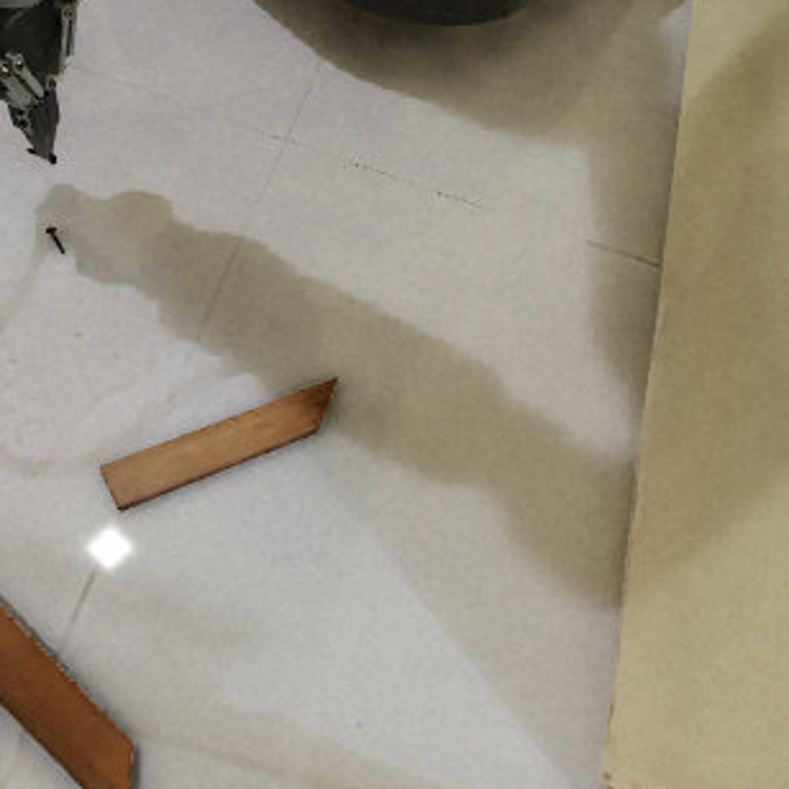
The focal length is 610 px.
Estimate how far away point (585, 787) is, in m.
0.410
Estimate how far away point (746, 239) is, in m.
0.454
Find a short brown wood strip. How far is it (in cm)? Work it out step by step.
Position in the image: (124, 482)
Edges: (110, 489), (327, 407)
Size in pixels = √((327 − 110)² + (489 − 407)²) = 232 px
Actual size ≈ 16.4 cm
Depth = focal length × actual size / size in pixels = 610 × 16.4 / 232 = 43.1 cm
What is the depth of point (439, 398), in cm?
49.2
